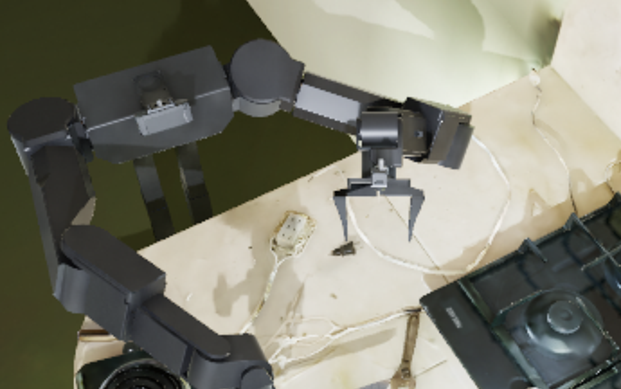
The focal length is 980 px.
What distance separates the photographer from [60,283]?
1.47 meters

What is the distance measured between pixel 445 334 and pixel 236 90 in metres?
0.57

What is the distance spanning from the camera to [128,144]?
177.9 centimetres

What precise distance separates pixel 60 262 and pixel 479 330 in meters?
0.73

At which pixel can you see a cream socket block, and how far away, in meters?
(299, 226), 1.891 meters

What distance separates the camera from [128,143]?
5.825 ft

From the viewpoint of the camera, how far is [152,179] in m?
2.08

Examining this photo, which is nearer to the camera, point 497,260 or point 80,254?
point 80,254

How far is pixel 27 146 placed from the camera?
1.69m

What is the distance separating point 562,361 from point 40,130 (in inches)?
38.80

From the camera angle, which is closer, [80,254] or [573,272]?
[80,254]

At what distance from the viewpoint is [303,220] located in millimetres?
1899

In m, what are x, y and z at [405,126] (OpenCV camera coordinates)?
(0.162, -0.114, 1.673)

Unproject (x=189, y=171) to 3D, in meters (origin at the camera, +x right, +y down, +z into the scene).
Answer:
(-0.258, -0.048, 2.103)

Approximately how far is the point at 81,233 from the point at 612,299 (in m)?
0.93

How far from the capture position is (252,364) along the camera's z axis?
1407 millimetres

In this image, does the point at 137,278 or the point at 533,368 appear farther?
the point at 533,368

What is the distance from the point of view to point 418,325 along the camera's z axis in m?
1.77
